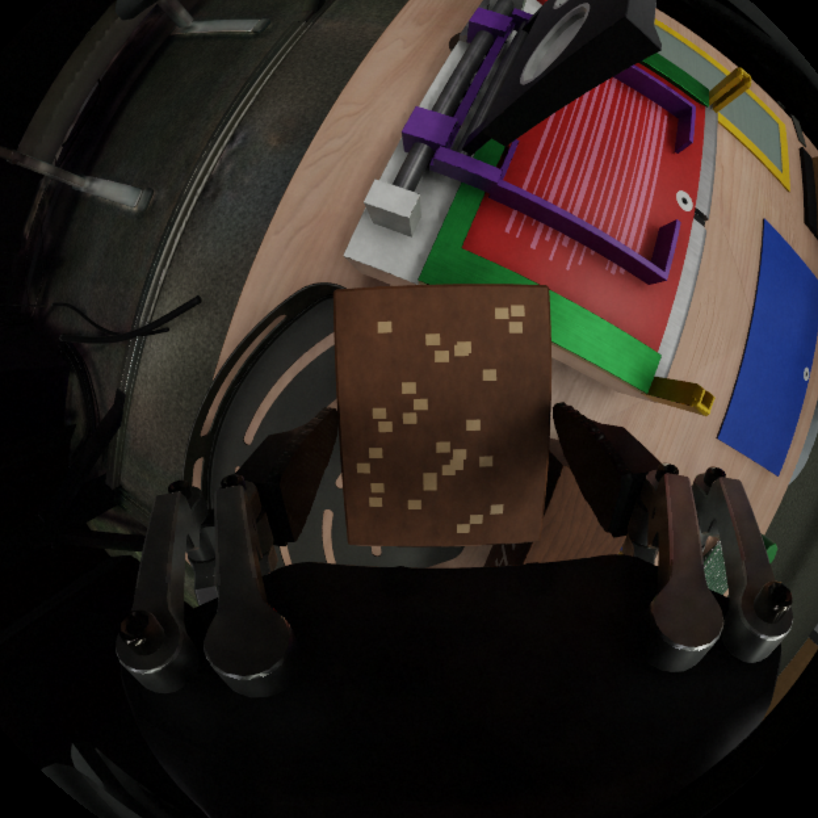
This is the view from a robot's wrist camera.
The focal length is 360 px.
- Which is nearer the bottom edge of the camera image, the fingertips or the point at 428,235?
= the fingertips
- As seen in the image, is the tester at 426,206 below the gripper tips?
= no
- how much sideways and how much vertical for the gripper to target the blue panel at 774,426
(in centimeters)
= right by 35.7 and down by 5.4
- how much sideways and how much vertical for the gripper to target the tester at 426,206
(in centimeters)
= left by 0.8 and up by 9.2
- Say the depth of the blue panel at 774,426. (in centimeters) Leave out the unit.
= 22.5
